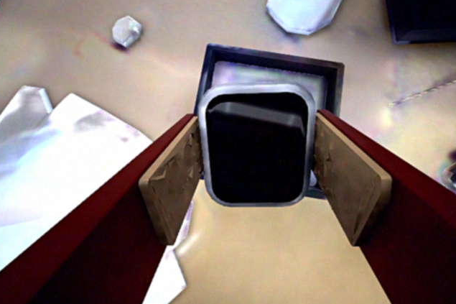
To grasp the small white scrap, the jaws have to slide left.
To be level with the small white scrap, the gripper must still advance 15.6 centimeters.
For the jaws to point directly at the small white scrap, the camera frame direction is up.
